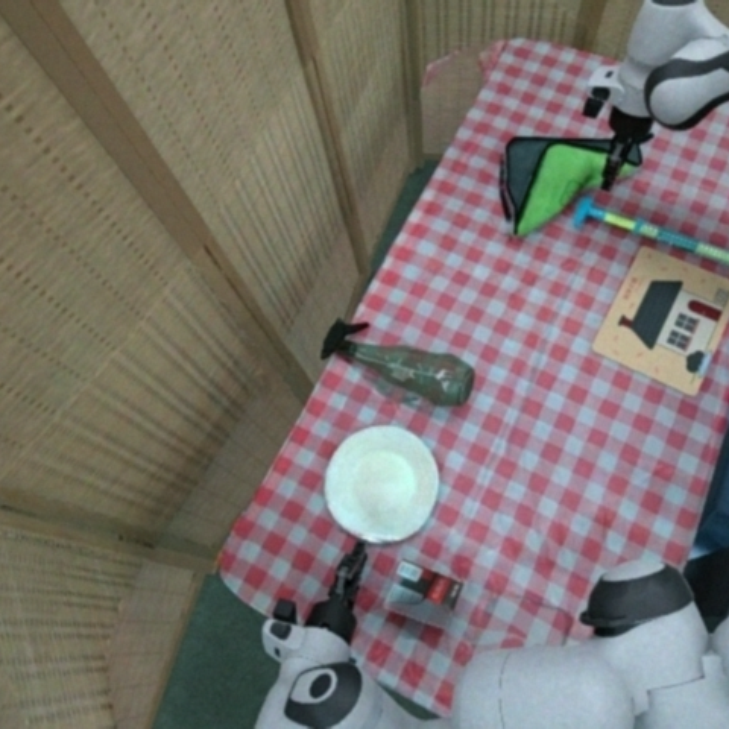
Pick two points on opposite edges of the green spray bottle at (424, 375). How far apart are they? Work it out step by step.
Real size ≈ 21.5 cm
Endpoints: (361, 364), (473, 385)
Apparent size = sqrt((473 - 361)^2 + (385 - 364)^2) = 114 px
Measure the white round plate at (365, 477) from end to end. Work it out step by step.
Real size ≈ 20.6 cm
Endpoints: (381, 425), (381, 542)
Apparent size = 542 - 425 = 117 px
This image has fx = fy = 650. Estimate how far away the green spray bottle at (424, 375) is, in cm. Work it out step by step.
Distance = focal length * real size / apparent size = 650 * 21.5 / 114 = 122.6 cm
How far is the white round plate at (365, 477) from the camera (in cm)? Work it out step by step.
Distance = focal length * real size / apparent size = 650 * 20.6 / 117 = 114.4 cm
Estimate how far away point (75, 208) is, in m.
0.861
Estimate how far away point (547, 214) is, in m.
1.332
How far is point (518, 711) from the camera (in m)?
0.634
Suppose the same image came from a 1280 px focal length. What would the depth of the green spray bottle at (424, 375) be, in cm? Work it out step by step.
Distance = focal length * real size / apparent size = 1280 * 21.5 / 114 = 241.4 cm
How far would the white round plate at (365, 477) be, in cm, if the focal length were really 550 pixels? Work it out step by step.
Distance = focal length * real size / apparent size = 550 * 20.6 / 117 = 96.8 cm
